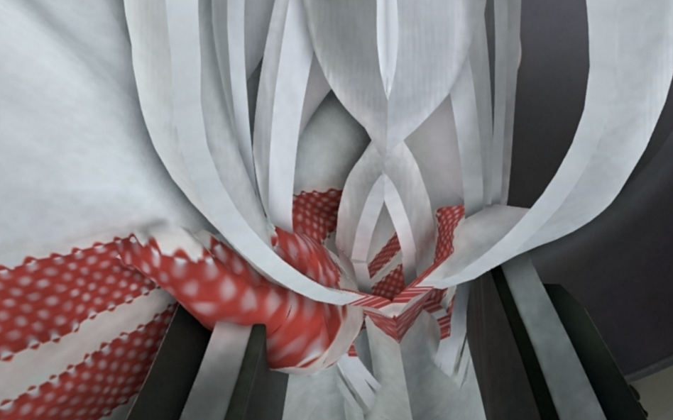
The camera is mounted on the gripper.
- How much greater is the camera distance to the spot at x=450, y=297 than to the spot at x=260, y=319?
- 0.023 m
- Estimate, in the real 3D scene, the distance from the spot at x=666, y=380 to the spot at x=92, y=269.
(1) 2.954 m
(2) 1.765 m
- 2
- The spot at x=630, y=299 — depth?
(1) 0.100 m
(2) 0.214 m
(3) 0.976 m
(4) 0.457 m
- 2
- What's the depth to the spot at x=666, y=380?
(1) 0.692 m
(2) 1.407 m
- 2
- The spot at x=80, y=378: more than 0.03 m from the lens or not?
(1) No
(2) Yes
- 2
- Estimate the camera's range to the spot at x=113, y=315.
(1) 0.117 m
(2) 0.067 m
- 2
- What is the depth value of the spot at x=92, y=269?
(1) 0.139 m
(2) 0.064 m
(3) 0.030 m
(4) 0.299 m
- 2
